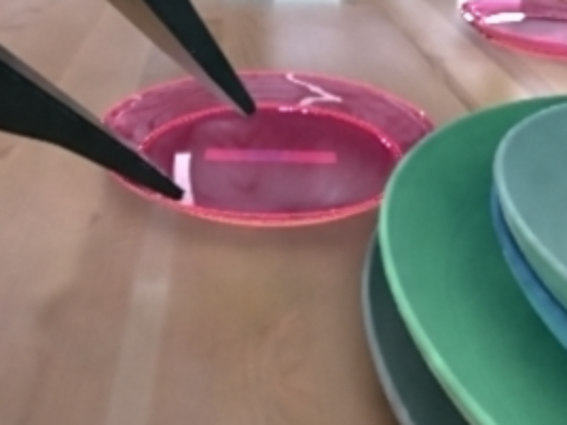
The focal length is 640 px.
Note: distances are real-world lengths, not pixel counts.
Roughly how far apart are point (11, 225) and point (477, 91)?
0.275 m

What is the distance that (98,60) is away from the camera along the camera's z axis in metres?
0.421

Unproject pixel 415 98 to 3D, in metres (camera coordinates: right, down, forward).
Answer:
(0.079, -0.068, 0.378)

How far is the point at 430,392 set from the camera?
6.61 inches

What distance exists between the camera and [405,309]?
0.471ft

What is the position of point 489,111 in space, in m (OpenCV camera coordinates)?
(0.083, -0.040, 0.250)

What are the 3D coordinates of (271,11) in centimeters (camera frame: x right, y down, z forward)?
(-0.8, -16.9, 54.4)

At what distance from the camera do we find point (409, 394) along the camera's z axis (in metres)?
0.163

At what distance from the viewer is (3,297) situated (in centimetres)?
21.3

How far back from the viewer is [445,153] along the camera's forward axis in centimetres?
23.2

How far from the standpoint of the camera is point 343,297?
21.5cm

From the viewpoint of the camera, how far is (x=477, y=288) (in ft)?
0.639

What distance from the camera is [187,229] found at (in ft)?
0.820
